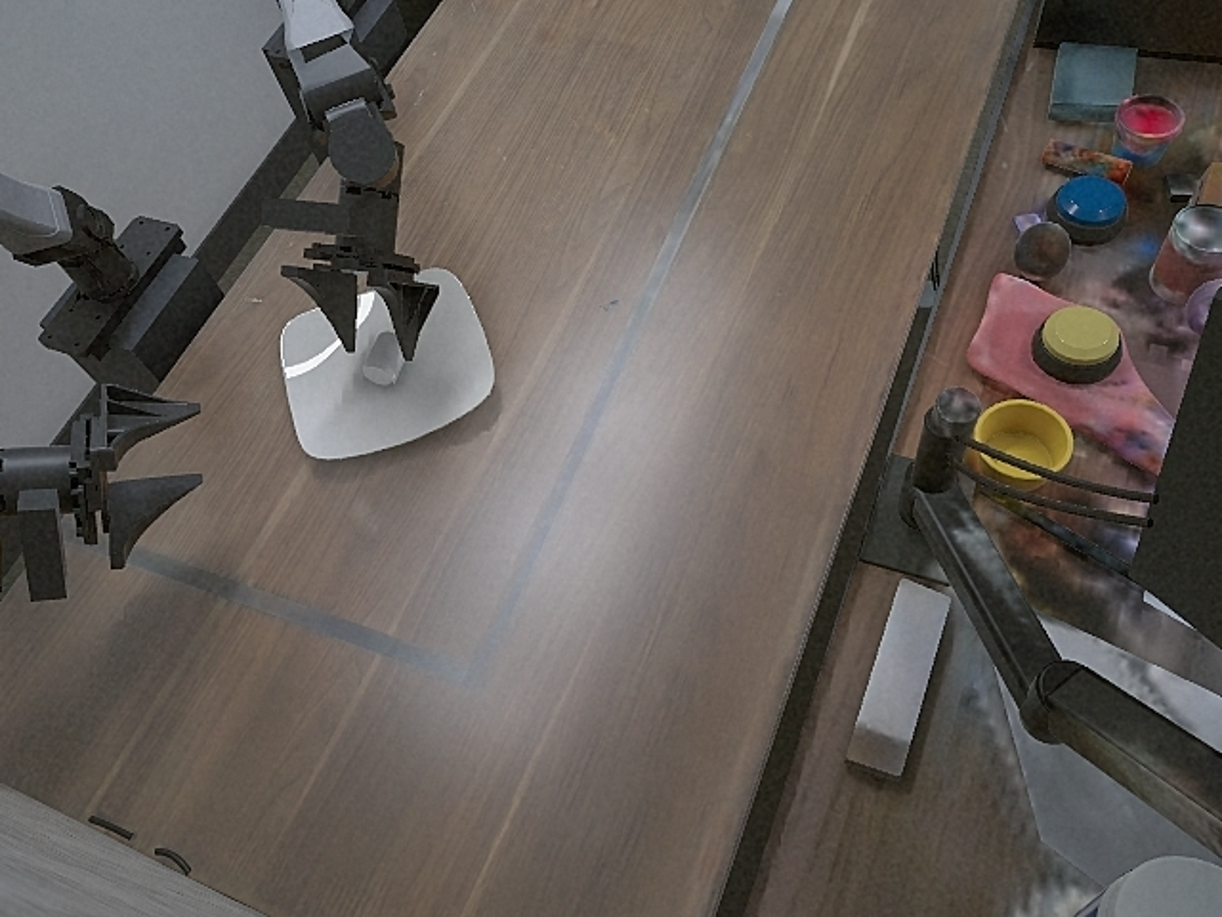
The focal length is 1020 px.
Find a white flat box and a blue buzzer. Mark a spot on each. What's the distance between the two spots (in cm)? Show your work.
White flat box: pixel (890, 749), depth ≈ 84.0 cm
Blue buzzer: pixel (1083, 199), depth ≈ 108.4 cm
Difference in the image plane ≈ 58.3 cm
Depth difference = 108.4 - 84.0 = 24.4 cm
Total distance = sqrt(difference in the image plane^2 + depth difference^2) = sqrt(58.3^2 + 24.4^2) = 63.2 cm
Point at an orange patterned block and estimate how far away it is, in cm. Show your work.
Pixel: (1091, 167)
Edges: (1044, 149), (1128, 174)
Span in the image = sqrt((1128 - 1044)^2 + (174 - 149)^2) = 88 px
Physical span ≈ 9.2 cm
Depth = focal length * physical span / span in the image = 1020 * 9.2 / 88 = 106.6 cm
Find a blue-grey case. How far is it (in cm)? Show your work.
Pixel: (1081, 88)
Edges: (1052, 80), (1133, 86)
Span in the image = sqrt((1133 - 1052)^2 + (86 - 80)^2) = 81 px
Physical span ≈ 8.9 cm
Depth = focal length * physical span / span in the image = 1020 * 8.9 / 81 = 112.1 cm
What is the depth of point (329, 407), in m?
1.053
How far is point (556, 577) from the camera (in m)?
0.926
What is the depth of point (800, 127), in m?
1.181
